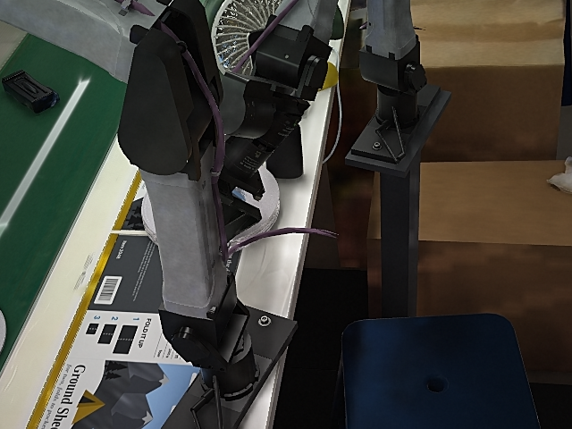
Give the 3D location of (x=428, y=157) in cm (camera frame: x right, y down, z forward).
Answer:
(31.9, -12.7, 187.7)

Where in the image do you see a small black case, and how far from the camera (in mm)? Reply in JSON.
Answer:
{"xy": [15, 88], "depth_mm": 1489}

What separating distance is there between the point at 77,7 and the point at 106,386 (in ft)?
1.662

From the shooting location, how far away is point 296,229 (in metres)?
0.984

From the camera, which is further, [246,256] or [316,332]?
[316,332]

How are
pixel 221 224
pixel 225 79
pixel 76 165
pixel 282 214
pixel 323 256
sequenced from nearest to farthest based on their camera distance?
pixel 221 224 → pixel 225 79 → pixel 282 214 → pixel 76 165 → pixel 323 256

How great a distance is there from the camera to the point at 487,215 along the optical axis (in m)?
1.682

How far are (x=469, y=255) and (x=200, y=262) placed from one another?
0.947 meters

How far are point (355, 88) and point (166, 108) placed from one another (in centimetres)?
115.2

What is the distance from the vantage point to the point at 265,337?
101.4cm

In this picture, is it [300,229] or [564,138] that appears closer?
[300,229]

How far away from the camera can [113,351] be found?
41.18 inches

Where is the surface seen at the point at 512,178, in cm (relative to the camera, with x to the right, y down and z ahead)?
(47.6, -7.6, 176.2)

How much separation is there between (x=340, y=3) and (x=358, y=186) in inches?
18.13

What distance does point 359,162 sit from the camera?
4.174ft

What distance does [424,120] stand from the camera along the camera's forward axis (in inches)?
52.65

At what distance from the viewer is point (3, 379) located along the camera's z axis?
1.026m

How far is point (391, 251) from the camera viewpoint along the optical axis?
58.75 inches
